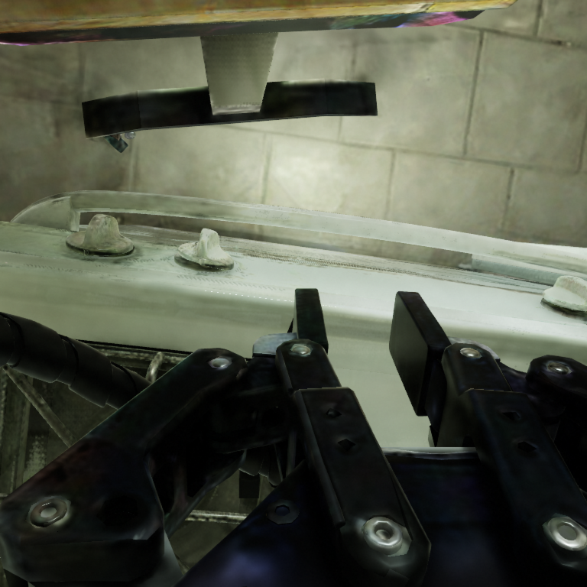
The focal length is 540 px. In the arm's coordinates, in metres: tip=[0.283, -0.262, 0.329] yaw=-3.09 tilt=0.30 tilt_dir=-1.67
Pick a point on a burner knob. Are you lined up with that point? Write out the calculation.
Burner knob: pixel (557, 299)
Where the gripper would land: (273, 258)
Error right in the image ≈ 0.258 m
Error up in the image ≈ -0.026 m
Image right, in the arm's axes = (cos(yaw), sin(yaw)) = (cos(-3.09), sin(-3.09)) = (-0.999, -0.052)
Image up, in the arm's axes = (-sin(yaw), cos(yaw)) = (0.052, -0.999)
Move = error right * image right + error up * image up = 0.258 * (-0.999, -0.052) + (-0.026) * (0.052, -0.999) = (-0.259, 0.013) m
New position = tip + move = (0.283, -0.262) + (-0.259, 0.013) = (0.024, -0.249) m
Length of the move = sqrt((-0.259)^2 + 0.013^2) = 0.259 m
Lined up (within 0.02 m)? 0.259 >= 0.02, so no
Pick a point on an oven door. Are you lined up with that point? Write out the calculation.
Oven door: pixel (69, 212)
Where the gripper would land: (273, 258)
Error right in the image ≈ -0.190 m
Error up in the image ≈ 0.035 m
Image right, in the arm's axes = (cos(yaw), sin(yaw)) = (cos(-3.09), sin(-3.09)) = (-0.999, -0.052)
Image up, in the arm's axes = (-sin(yaw), cos(yaw)) = (0.052, -0.999)
Move = error right * image right + error up * image up = -0.190 * (-0.999, -0.052) + 0.035 * (0.052, -0.999) = (0.192, -0.025) m
New position = tip + move = (0.283, -0.262) + (0.192, -0.025) = (0.475, -0.287) m
Length of the move = sqrt(0.192^2 + (-0.025)^2) = 0.194 m
Lined up (within 0.02 m)? 0.194 >= 0.02, so no
